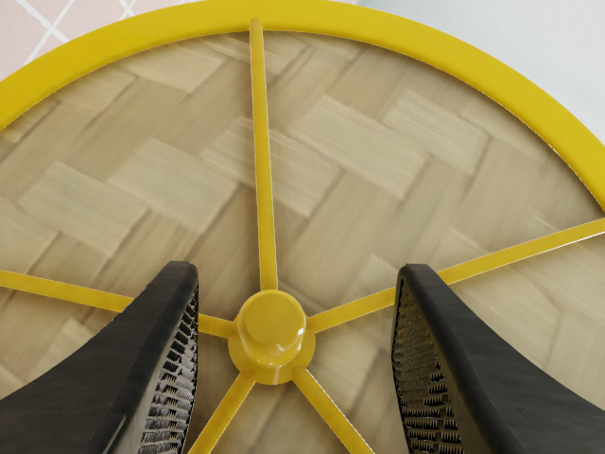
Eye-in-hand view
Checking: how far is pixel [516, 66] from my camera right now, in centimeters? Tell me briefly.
The camera is separated from pixel [516, 66] by 87 cm.
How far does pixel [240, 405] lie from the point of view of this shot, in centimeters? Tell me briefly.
The estimated depth of pixel [240, 405] from the camera is 13 cm.
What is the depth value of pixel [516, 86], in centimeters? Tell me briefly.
The z-distance from the camera to pixel [516, 86] is 19 cm.
